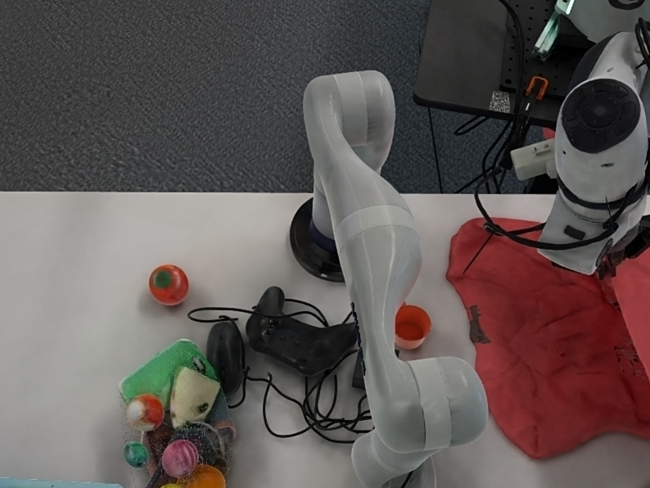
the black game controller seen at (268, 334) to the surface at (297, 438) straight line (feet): 0.5
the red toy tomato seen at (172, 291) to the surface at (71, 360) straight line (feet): 0.6
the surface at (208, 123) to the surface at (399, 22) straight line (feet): 2.2
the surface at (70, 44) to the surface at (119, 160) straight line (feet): 1.5
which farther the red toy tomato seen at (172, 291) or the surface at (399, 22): surface at (399, 22)
